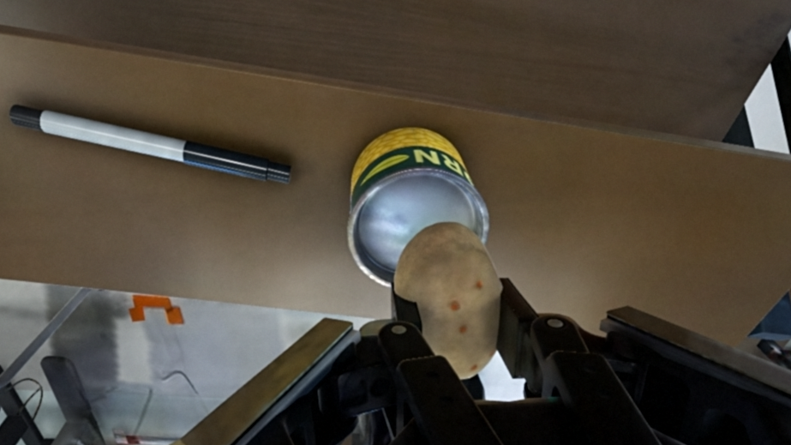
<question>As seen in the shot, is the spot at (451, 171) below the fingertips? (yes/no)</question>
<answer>No.</answer>
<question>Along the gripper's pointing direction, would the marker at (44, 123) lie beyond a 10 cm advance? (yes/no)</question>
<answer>no</answer>
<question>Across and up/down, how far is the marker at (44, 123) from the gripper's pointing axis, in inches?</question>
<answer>Move 7.4 in to the left and 2.4 in up.</answer>
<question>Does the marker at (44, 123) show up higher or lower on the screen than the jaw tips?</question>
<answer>In the photo, the marker at (44, 123) appears higher than the jaw tips.</answer>
